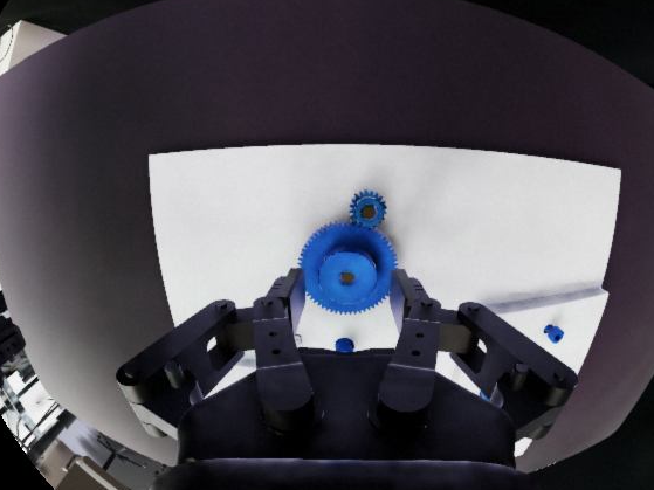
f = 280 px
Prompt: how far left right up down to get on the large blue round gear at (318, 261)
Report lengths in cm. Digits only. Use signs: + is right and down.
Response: -1.7, -0.8

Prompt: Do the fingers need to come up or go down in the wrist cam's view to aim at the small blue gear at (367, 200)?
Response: up

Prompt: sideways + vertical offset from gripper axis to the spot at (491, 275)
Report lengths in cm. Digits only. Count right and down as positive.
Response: +10.3, +1.1

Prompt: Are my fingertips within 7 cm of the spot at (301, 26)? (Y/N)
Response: N.

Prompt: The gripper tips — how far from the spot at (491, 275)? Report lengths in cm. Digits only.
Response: 10.9

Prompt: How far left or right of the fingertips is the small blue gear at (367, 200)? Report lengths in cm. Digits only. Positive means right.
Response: +1.1

